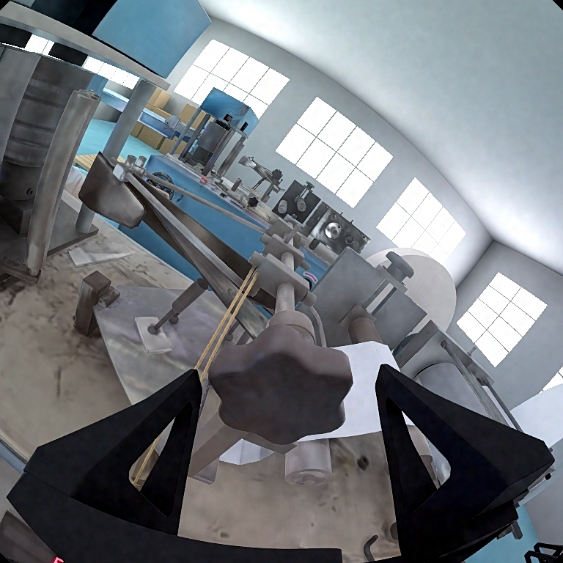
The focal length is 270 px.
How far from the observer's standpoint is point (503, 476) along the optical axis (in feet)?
0.097

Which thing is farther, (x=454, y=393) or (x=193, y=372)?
(x=454, y=393)

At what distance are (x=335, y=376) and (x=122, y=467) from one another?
75mm

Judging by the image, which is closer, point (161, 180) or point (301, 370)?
point (301, 370)

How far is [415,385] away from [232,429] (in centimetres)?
12.2

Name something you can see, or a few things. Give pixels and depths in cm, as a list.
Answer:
- pale grey scrap (104, 253): 45.7 cm

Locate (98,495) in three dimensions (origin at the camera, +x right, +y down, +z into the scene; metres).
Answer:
(-0.041, 0.048, 0.036)

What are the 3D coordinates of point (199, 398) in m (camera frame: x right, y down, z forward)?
(-0.036, 0.051, 0.106)

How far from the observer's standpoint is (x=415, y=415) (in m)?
0.070

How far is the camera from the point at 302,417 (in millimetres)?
101

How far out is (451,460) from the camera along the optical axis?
48 mm

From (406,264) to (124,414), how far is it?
1.567 feet

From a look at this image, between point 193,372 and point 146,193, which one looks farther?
point 146,193

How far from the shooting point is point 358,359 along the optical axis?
1.236 ft

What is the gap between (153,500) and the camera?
2.68 inches

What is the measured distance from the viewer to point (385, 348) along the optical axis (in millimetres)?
400

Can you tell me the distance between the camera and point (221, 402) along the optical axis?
104mm

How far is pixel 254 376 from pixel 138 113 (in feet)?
1.599
